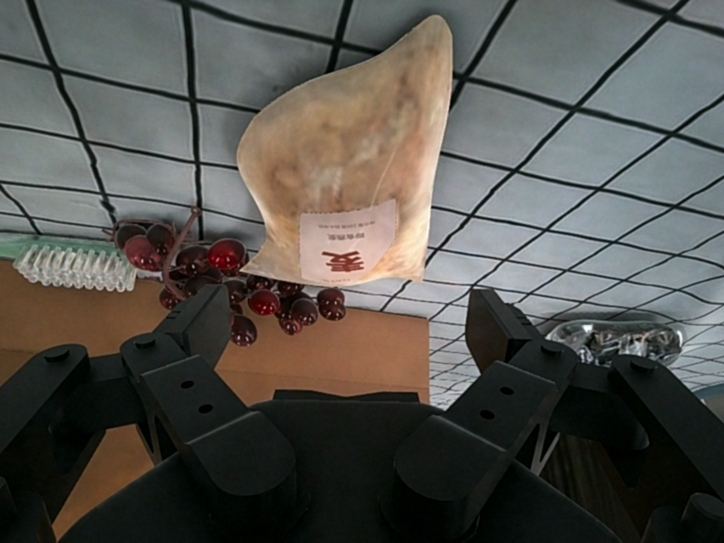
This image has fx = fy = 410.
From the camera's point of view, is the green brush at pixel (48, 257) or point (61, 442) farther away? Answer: The green brush at pixel (48, 257) is the farther one.
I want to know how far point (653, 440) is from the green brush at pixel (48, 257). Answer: The distance is about 29.8 centimetres.
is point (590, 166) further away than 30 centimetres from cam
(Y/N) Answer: N
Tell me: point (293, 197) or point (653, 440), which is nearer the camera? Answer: Point (653, 440) is closest.
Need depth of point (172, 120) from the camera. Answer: It's about 16.8 centimetres away.
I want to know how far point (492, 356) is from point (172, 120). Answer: It comes to 15.2 centimetres.
